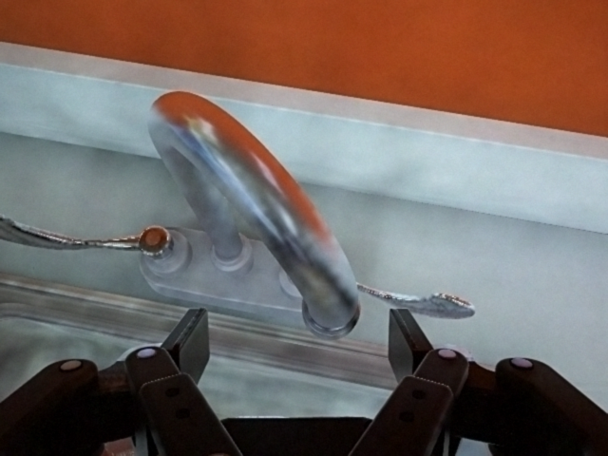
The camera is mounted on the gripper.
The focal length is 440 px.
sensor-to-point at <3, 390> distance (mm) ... 395
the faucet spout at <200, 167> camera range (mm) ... 119
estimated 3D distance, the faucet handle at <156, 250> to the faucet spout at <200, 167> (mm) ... 188
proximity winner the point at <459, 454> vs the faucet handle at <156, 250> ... faucet handle at <156, 250>
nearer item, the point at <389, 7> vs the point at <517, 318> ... point at <389, 7>
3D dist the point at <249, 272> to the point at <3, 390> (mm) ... 267
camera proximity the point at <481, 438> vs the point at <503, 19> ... point at <481, 438>
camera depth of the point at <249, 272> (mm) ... 326
